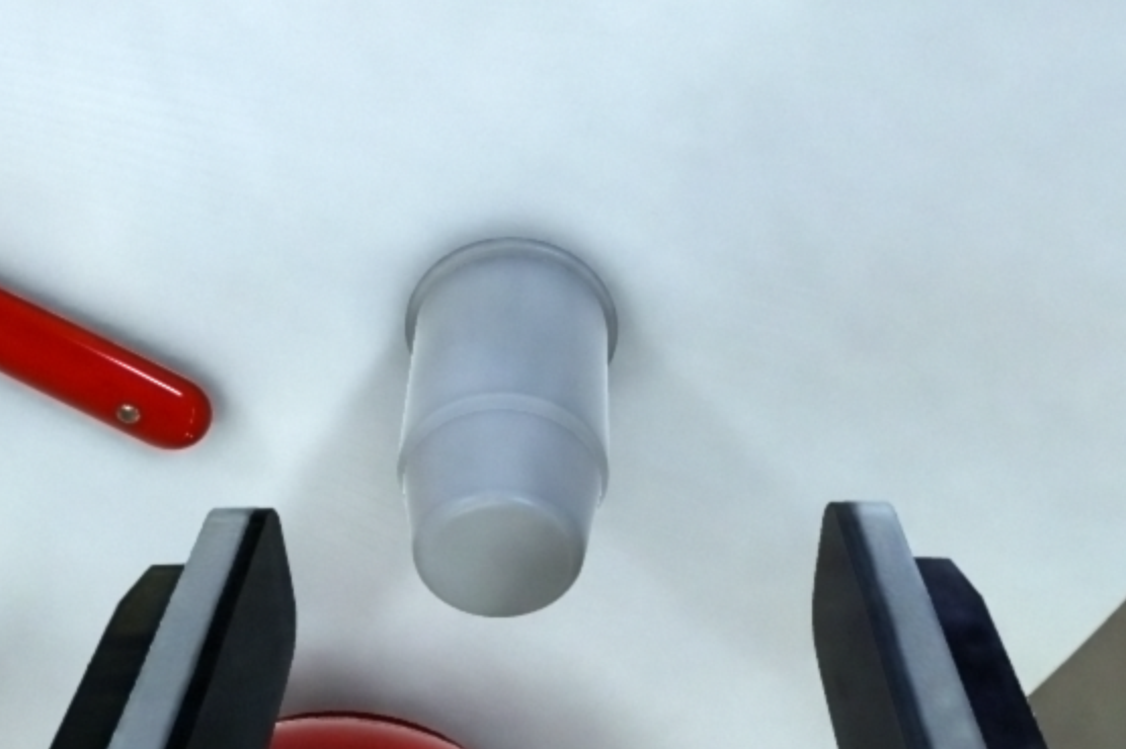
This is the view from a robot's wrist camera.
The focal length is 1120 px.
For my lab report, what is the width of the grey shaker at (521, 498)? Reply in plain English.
I'd put it at 3.7 cm.
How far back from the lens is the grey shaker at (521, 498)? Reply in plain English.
Its depth is about 18.1 cm.
